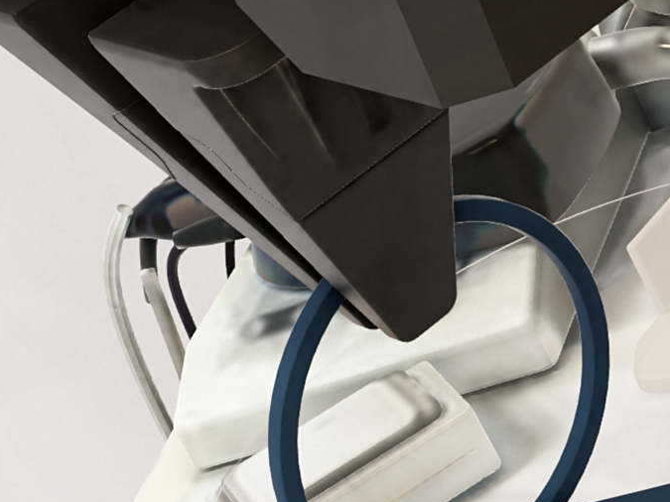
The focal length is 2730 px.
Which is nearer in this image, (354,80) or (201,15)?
(354,80)

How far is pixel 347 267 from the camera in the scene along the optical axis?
1.226ft

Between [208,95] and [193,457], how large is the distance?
0.372m

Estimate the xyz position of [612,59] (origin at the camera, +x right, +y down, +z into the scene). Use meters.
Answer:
(0.073, -0.050, 0.716)

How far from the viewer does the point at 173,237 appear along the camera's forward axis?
752mm

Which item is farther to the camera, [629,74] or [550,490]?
[629,74]

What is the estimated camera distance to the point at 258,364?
695 millimetres

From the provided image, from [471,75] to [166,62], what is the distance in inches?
2.47

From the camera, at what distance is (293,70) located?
35.6 cm

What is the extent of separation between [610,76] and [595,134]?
1.61 inches

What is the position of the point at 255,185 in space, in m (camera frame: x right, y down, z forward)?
(-0.010, -0.009, 0.358)

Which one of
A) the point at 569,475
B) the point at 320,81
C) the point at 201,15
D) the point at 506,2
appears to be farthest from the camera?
the point at 569,475

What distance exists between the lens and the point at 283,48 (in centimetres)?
30.2

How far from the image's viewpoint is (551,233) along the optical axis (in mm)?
408

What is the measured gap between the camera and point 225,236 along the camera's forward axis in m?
0.742

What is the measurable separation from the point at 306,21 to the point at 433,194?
3.50 inches

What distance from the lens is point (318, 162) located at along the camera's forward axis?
36.0 centimetres
